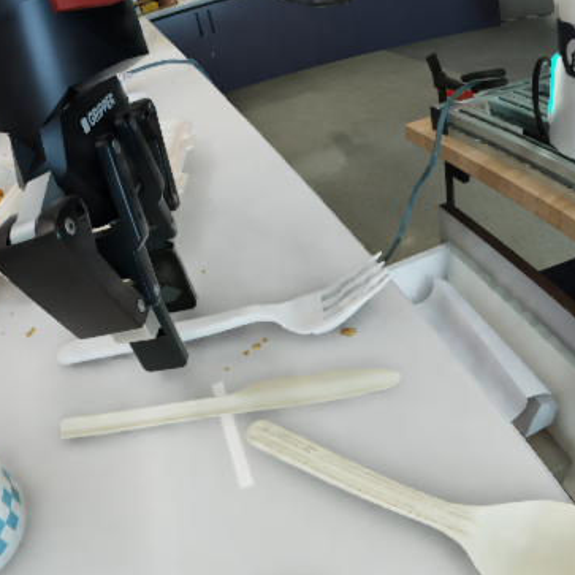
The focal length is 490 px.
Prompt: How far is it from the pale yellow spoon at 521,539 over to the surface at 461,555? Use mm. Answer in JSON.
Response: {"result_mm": 20}

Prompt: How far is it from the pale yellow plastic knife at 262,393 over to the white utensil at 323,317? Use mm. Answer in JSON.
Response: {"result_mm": 49}

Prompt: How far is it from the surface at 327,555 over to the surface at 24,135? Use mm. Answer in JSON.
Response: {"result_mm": 166}

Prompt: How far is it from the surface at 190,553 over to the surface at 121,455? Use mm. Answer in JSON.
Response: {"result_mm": 58}

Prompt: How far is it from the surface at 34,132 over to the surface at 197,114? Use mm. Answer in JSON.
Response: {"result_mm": 457}

